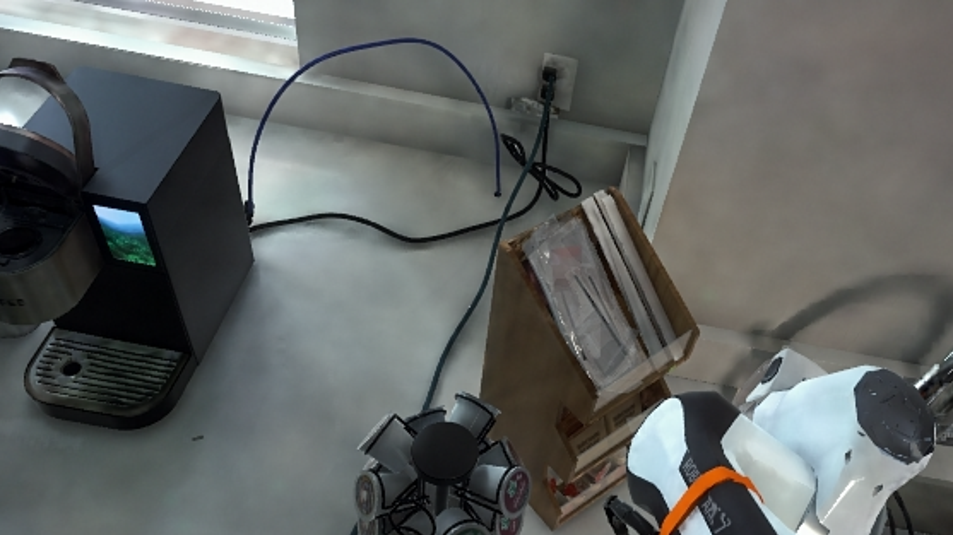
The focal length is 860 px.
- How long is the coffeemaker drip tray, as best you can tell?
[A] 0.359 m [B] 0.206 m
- B
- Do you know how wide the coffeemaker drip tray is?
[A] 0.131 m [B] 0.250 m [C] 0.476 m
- A
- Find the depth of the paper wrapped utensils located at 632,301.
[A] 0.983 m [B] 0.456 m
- A
